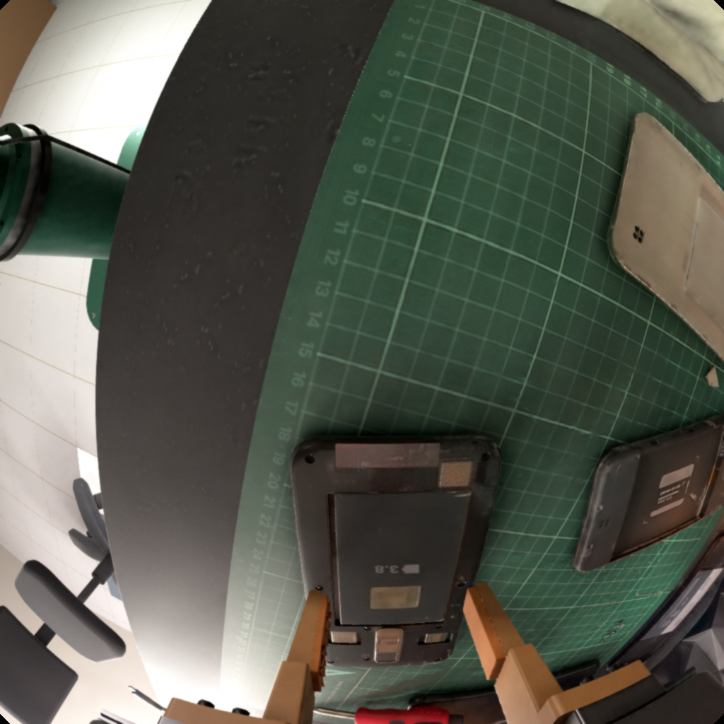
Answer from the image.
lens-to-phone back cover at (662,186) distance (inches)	4
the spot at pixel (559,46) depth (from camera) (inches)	3
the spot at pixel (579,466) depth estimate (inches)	5
